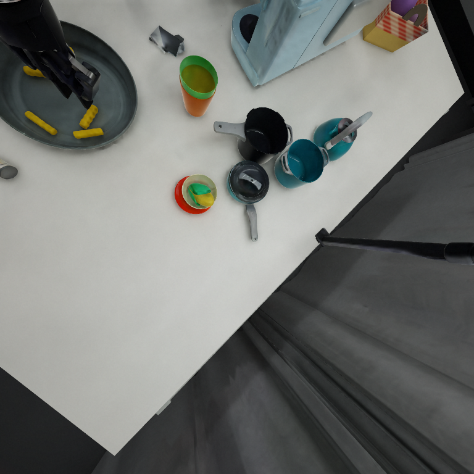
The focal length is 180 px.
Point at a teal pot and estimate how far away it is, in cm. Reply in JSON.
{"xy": [295, 171], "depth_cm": 55.0}
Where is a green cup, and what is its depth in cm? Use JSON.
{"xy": [204, 87], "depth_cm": 43.0}
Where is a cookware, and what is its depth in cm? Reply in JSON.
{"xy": [254, 177], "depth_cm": 48.1}
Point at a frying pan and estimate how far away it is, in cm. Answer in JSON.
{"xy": [253, 212], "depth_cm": 48.2}
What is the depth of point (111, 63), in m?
0.397
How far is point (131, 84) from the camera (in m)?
0.396
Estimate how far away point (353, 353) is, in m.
0.604
